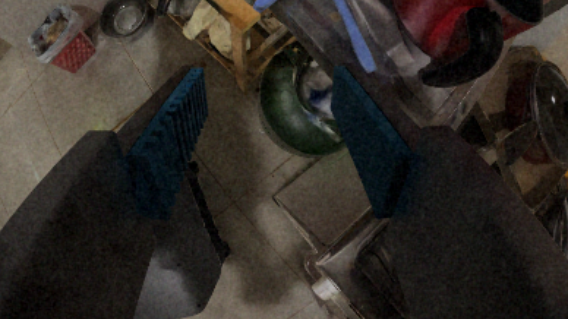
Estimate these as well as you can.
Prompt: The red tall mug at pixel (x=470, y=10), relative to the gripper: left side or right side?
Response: Right.

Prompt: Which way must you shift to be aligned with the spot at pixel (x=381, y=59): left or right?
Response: Right.

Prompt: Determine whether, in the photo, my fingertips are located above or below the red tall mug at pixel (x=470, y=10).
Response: Below.

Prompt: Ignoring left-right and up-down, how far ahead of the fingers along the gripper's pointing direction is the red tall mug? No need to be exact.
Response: 11cm.

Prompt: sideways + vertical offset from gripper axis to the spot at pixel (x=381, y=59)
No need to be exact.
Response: Right 12cm, then down 4cm.

